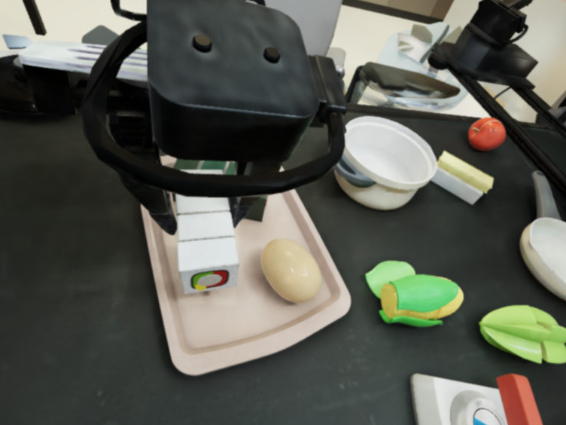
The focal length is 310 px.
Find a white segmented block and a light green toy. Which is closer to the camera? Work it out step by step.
White segmented block: pixel (193, 221), depth ≈ 21.2 cm
Light green toy: pixel (519, 324), depth ≈ 27.4 cm
Comparison: 21.2 < 27.4
Closer to the camera: white segmented block
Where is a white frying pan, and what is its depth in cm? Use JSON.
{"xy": [560, 255], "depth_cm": 39.8}
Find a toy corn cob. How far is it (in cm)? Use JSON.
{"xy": [414, 322], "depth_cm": 26.1}
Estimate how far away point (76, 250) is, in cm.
25.1
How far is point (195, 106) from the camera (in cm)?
7.6
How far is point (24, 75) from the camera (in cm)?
32.8
